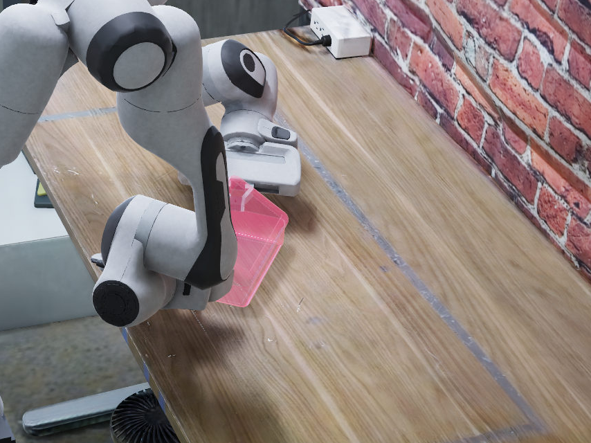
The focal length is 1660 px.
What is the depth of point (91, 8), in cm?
196.4
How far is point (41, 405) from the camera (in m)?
3.677
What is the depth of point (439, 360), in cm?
245.8
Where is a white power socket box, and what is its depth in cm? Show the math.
Pixel: (345, 36)
Edge pixels: (291, 36), (366, 30)
Apparent size = √((366 - 291)² + (36 - 30)²) = 75 px
True size ≈ 15.3 cm
Distance = focal length · true size / apparent size = 1660 · 15.3 / 75 = 338.6 cm
